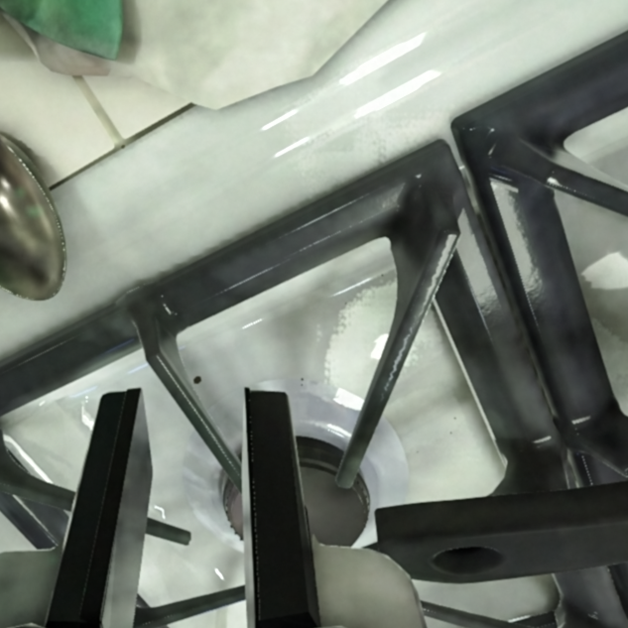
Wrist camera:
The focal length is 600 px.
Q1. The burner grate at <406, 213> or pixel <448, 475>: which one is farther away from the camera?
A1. Pixel <448, 475> is the more distant one.

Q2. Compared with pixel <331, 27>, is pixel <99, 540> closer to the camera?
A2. yes

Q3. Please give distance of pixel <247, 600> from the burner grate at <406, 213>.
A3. About 14.1 centimeters apart.

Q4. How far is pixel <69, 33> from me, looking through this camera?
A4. 15.1 centimeters from the camera.

